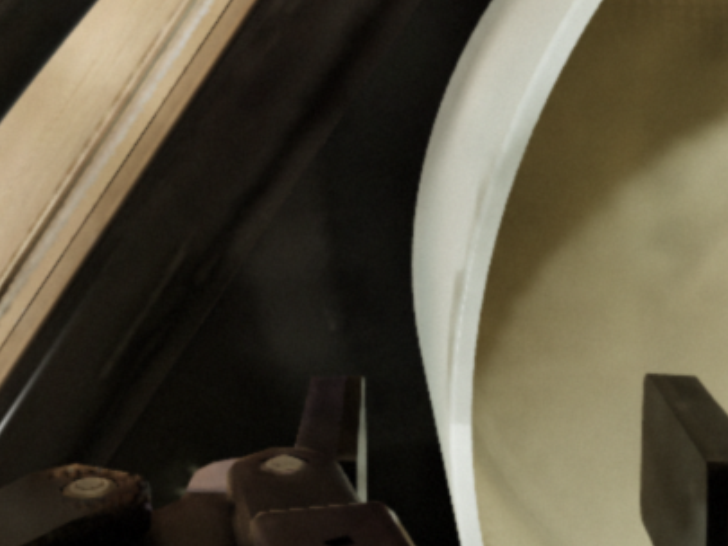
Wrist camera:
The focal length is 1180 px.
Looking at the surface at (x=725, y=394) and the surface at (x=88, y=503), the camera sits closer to the surface at (x=88, y=503).
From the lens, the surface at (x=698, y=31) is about two hundred eighty-four millimetres away.
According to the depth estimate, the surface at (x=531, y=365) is three hundred one millimetres from the camera.
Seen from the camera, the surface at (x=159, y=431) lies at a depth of three hundred ten millimetres.
